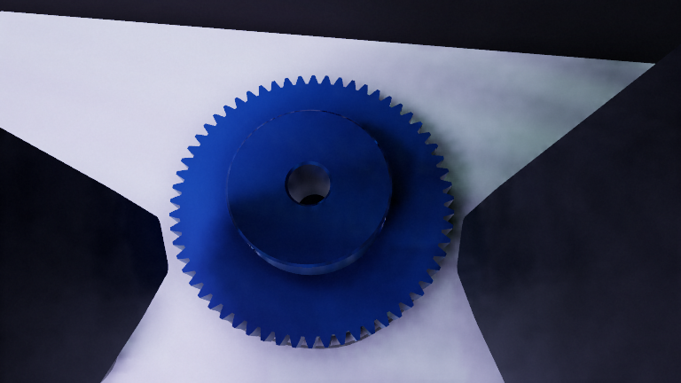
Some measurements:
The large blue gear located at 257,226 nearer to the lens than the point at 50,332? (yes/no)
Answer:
no
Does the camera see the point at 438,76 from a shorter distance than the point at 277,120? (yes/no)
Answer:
no
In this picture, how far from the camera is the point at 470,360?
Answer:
102 millimetres
